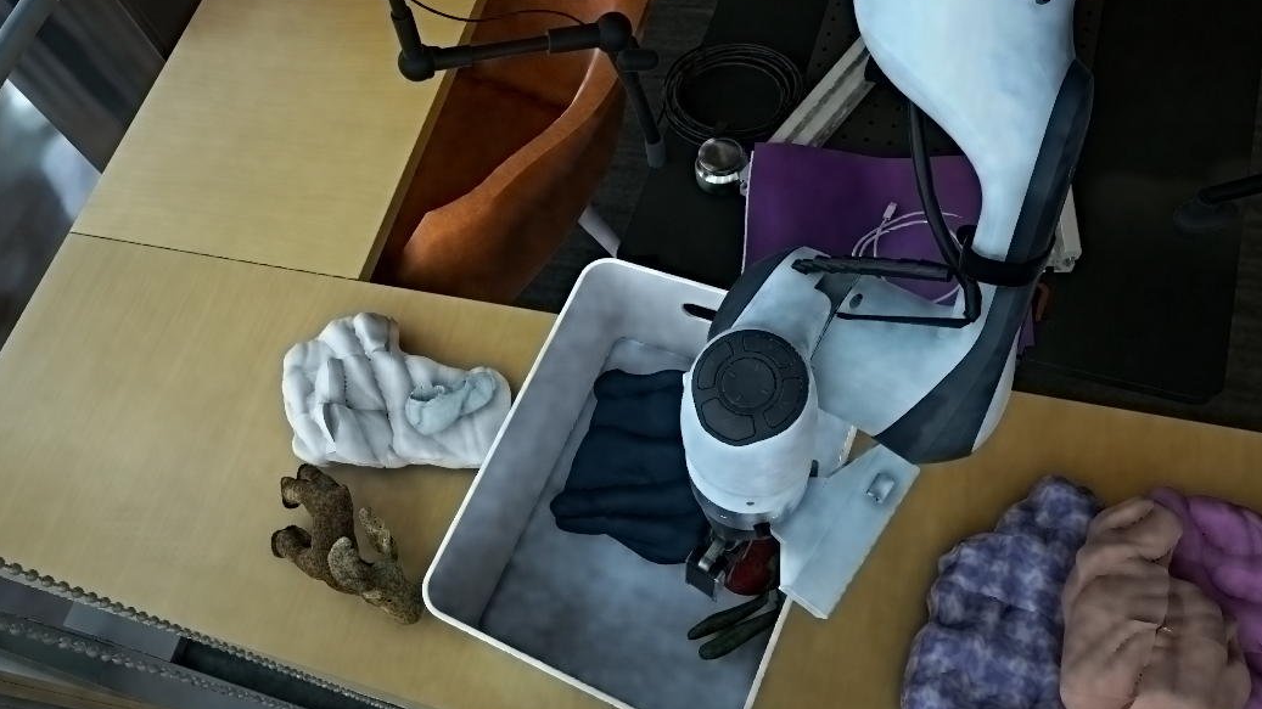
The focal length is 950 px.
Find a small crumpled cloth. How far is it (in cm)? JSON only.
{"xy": [430, 404], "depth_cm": 101.1}
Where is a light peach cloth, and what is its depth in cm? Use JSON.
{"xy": [1165, 651], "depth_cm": 74.9}
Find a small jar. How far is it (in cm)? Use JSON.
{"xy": [719, 178], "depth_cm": 109.1}
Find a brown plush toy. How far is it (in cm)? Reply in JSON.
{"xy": [330, 522], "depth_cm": 96.9}
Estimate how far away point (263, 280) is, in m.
1.230
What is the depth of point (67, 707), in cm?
28.4
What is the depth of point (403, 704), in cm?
94.6
